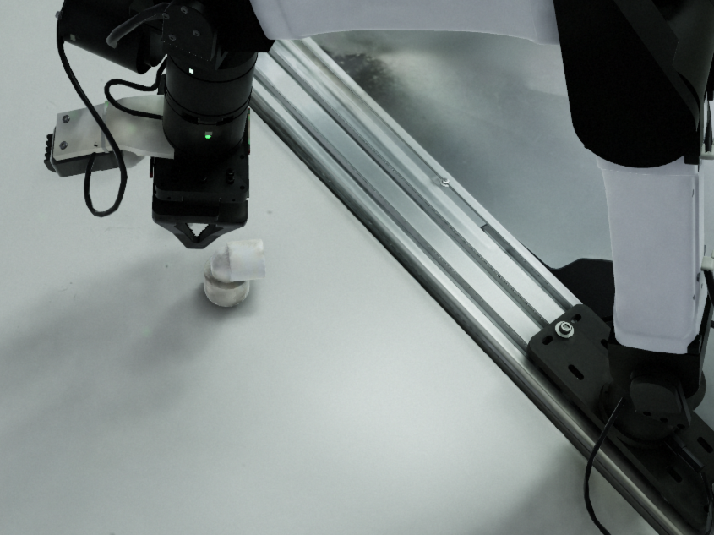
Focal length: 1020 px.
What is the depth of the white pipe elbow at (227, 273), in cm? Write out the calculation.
True size ≈ 5.4 cm
Edge pixels: (203, 276), (266, 270)
Size in pixels = √((266 - 203)² + (276 - 270)²) = 63 px
Depth = focal length · true size / size in pixels = 1020 · 5.4 / 63 = 87.4 cm
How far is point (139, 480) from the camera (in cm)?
77.5
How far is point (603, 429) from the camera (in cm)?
78.8
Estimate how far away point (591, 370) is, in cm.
83.9
